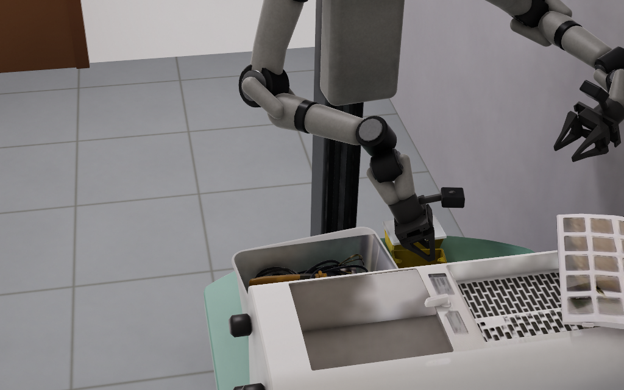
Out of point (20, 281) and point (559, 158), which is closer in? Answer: Point (559, 158).
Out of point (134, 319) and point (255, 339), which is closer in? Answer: Point (255, 339).
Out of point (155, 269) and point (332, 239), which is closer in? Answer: Point (332, 239).
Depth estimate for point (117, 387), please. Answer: 2.57 m.
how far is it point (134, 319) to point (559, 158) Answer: 1.37 m.
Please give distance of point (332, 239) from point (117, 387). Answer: 1.19 m.
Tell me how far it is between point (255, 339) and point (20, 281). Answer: 1.81 m.
